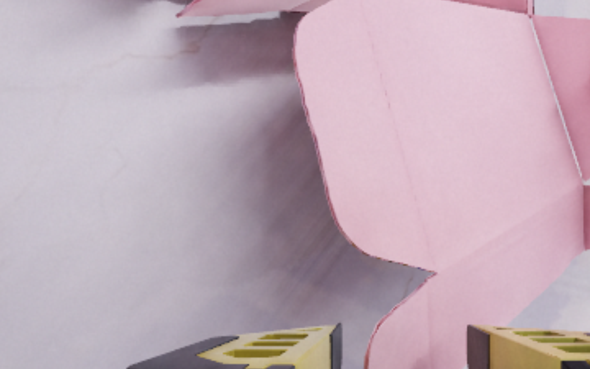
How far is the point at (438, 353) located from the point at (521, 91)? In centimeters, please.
Close to 13.1 cm.
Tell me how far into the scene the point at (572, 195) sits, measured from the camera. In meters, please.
I'd estimate 0.203 m.
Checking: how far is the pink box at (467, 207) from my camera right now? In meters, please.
Maybe 0.148 m.
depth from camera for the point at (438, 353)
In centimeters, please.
Estimated at 14.2 cm.
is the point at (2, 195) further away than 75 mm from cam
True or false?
true
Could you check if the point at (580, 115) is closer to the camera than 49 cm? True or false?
true
